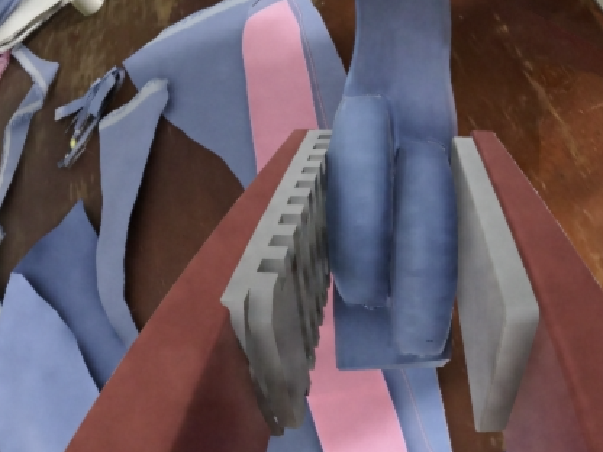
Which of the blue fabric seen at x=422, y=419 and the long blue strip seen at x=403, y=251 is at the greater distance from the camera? the blue fabric
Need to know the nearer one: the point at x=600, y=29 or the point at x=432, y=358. the point at x=432, y=358
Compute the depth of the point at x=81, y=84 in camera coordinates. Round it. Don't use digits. eighteen inches
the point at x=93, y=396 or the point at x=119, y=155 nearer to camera the point at x=93, y=396
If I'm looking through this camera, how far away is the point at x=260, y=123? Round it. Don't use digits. fourteen inches
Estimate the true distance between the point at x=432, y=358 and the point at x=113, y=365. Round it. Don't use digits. fourteen inches
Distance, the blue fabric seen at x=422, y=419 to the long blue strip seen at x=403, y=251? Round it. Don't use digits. ten inches
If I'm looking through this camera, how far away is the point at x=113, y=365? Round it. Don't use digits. fourteen inches
